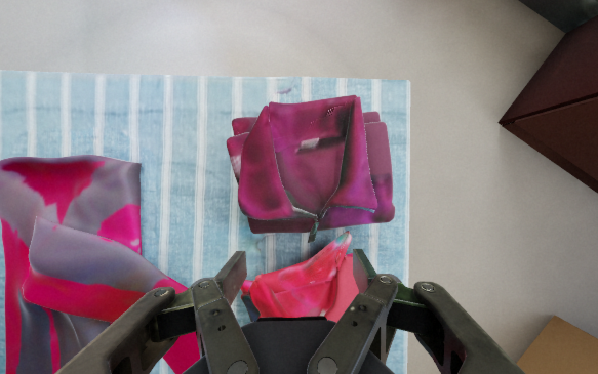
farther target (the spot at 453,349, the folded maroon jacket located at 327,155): The folded maroon jacket located at 327,155.
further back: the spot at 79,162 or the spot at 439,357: The spot at 79,162.
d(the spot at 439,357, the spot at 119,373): 13 centimetres.
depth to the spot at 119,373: 8 centimetres.
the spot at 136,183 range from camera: 43 centimetres.
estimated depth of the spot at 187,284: 44 centimetres.
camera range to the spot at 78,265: 39 centimetres.
